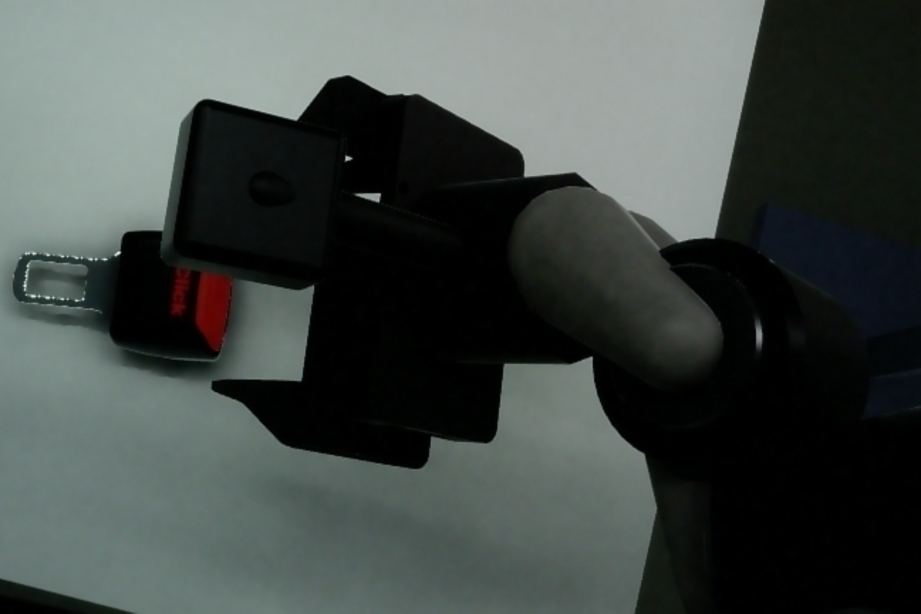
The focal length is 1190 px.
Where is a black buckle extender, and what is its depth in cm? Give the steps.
Position in the image: (178, 302)
Edges: (15, 264), (230, 307)
Apparent span = √((230 - 15)² + (307 - 264)²) = 219 px
Real span ≈ 8.9 cm
Distance = focal length × real span / apparent span = 1190 × 8.9 / 219 = 48.4 cm
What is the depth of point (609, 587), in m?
0.521
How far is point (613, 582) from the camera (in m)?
0.522
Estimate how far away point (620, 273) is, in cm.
29.8
